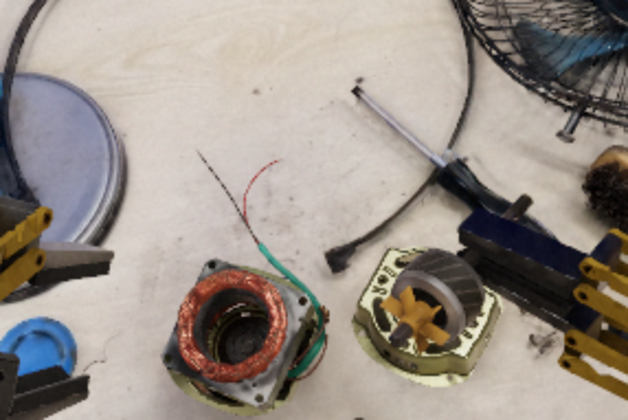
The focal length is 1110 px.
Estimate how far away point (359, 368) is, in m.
0.753
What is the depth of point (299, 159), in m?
0.837
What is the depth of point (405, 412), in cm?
73.4
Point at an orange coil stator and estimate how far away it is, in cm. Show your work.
Location: (273, 357)
Endpoints: (180, 309), (296, 358)
Span in the image = √((296 − 180)² + (358 − 309)²) = 126 px
Actual span ≈ 7.9 cm
Depth = focal length × actual span / span in the image = 1110 × 7.9 / 126 = 69.6 cm
